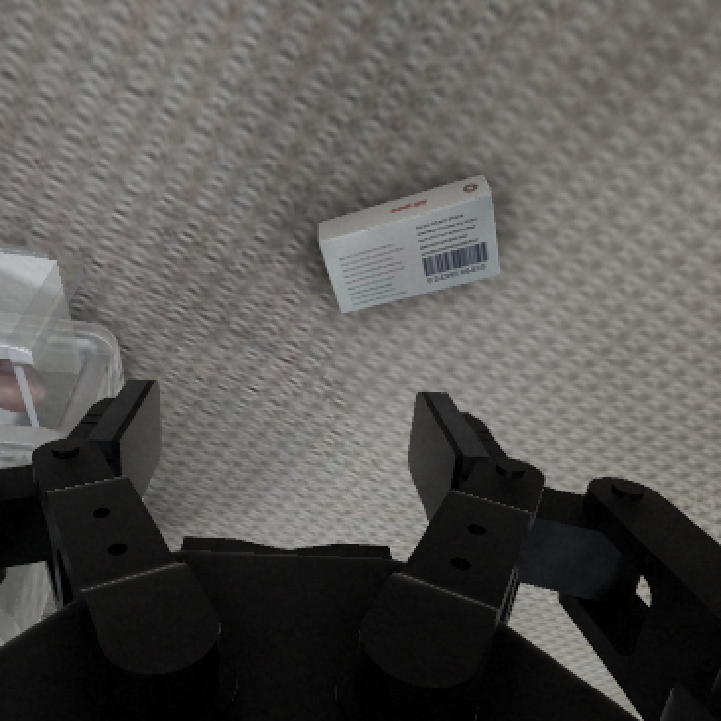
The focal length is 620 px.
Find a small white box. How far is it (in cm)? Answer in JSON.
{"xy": [420, 251], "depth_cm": 20.4}
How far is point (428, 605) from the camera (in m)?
0.07
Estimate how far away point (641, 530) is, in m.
0.10
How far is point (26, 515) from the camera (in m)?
0.11
